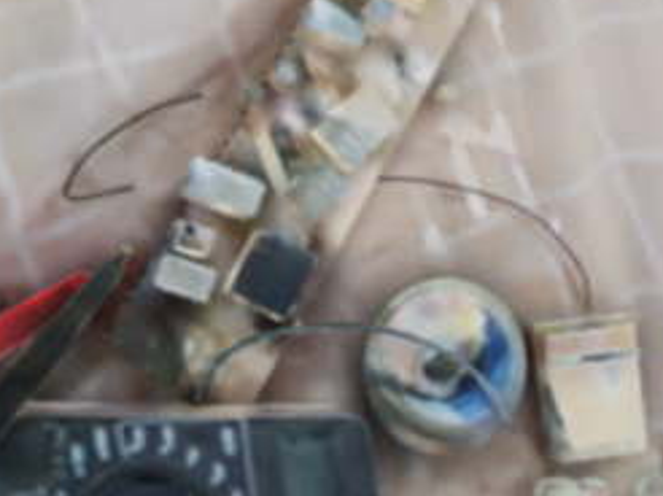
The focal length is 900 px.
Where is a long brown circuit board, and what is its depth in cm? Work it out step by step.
Position in the image: (322, 144)
Edges: (242, 92), (382, 169)
Apparent size = √((382 − 242)² + (169 − 92)²) = 160 px
Physical size ≈ 4.9 cm
Depth = focal length × physical size ÷ apparent size = 900 × 4.9 ÷ 160 = 27.6 cm
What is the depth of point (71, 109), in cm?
24.9
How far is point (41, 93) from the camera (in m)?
0.246
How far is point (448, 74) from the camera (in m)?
0.288
